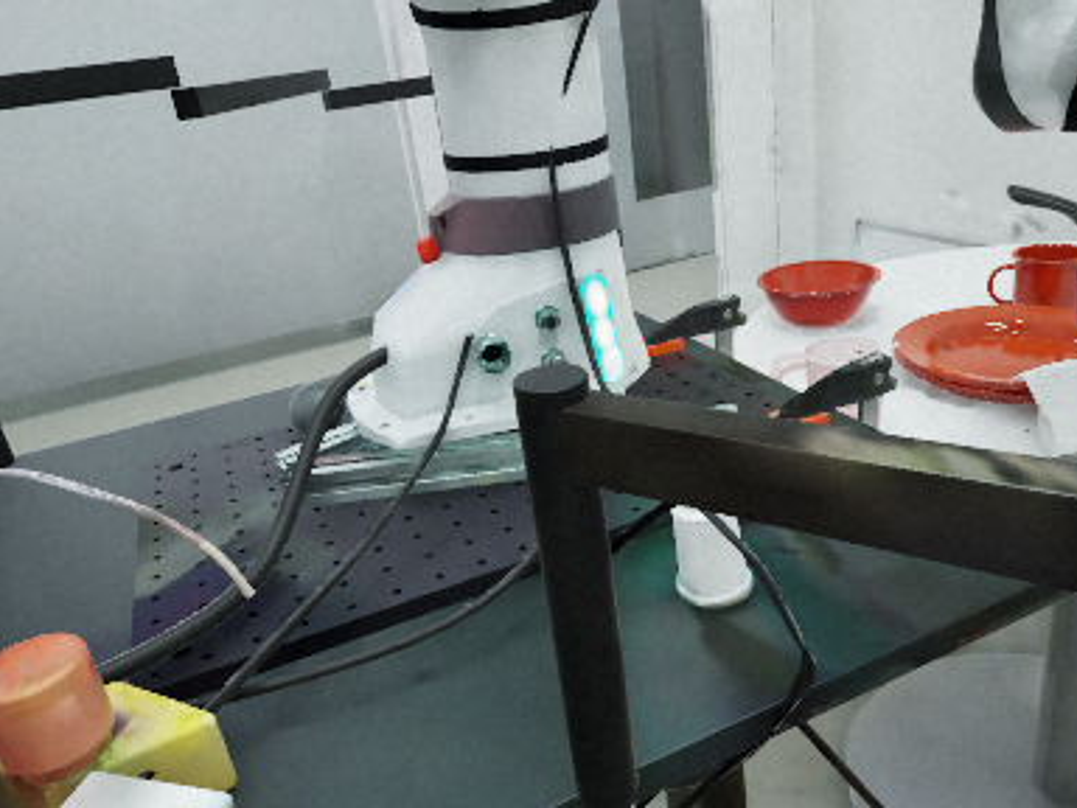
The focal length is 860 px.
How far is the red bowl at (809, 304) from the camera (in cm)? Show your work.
Actual size ~ 13.6 cm
Edge pixels: (765, 293), (871, 293)
Size in the image = 871 - 765 = 106 px
Depth = focal length * actual size / size in the image = 860 * 13.6 / 106 = 110.3 cm
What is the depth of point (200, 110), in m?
0.725
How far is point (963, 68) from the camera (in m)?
1.907
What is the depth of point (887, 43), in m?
2.082
